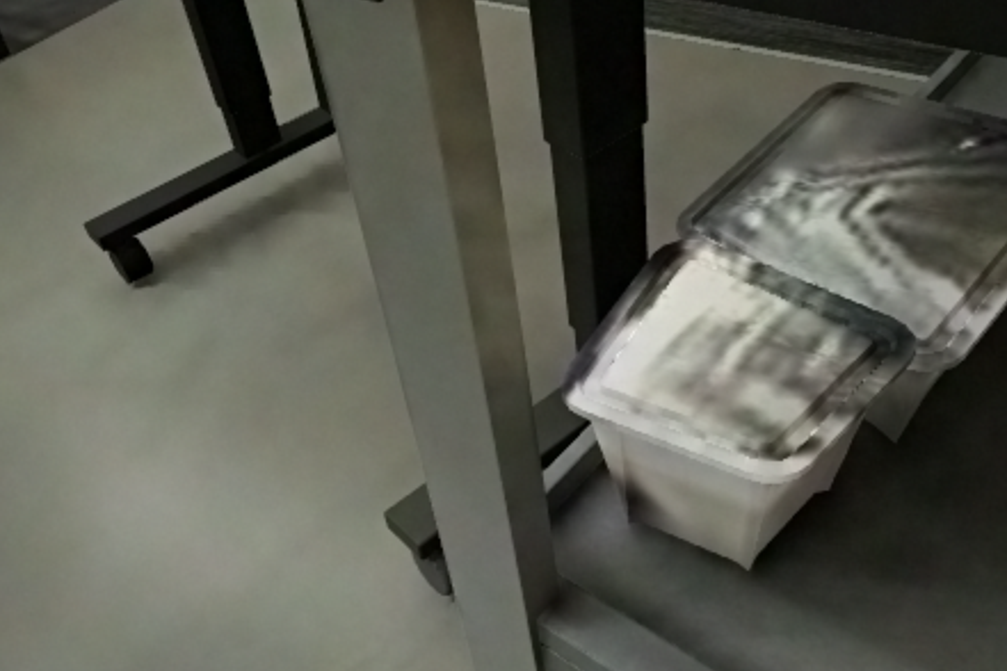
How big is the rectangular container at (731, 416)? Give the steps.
Actual size ~ 13.3 cm
Edge pixels: (637, 522), (796, 276)
Apparent size = sqrt((796 - 637)**2 + (522 - 276)**2) = 293 px
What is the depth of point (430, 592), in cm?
105.8
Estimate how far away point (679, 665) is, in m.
0.409
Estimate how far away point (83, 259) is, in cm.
164.0
